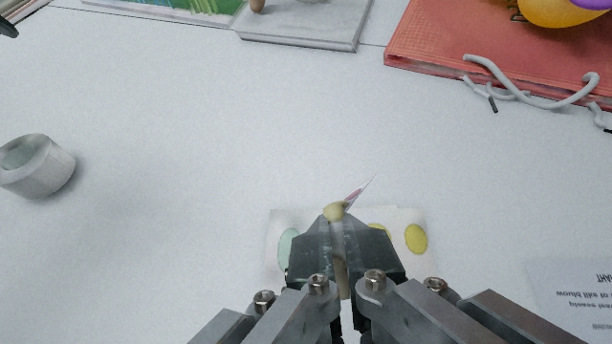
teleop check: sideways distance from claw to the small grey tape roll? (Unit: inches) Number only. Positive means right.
-11.2
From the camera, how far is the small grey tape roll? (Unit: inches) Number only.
10.8
